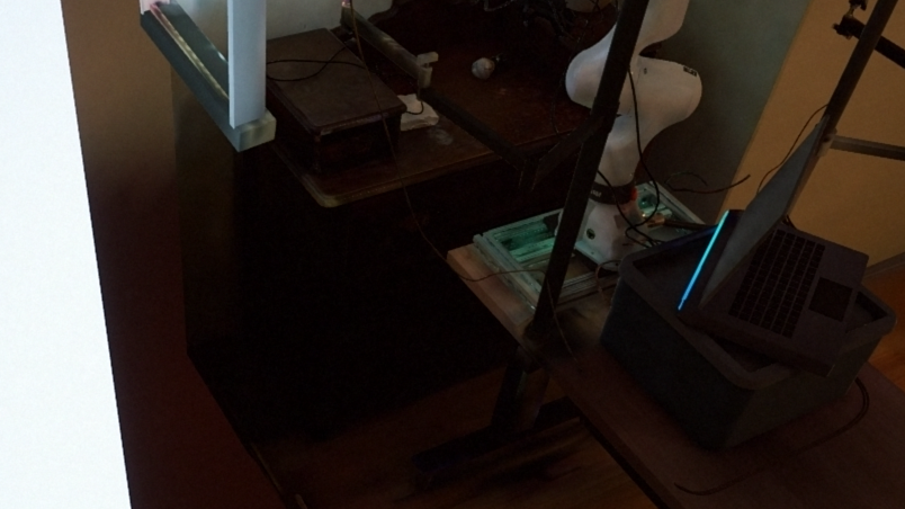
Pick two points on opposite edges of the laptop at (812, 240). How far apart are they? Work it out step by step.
True size ≈ 26.2 cm
Endpoints: (733, 209), (867, 262)
Size in pixels = √((867 - 733)² + (262 - 209)²) = 144 px
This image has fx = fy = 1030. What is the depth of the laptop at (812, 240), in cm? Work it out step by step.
Depth = focal length · true size / size in pixels = 1030 · 26.2 / 144 = 187.4 cm
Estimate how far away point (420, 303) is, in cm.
276.6
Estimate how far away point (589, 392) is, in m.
1.962
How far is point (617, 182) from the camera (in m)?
2.094
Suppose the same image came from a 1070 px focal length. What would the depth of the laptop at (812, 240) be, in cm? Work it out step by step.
Depth = focal length · true size / size in pixels = 1070 · 26.2 / 144 = 194.7 cm
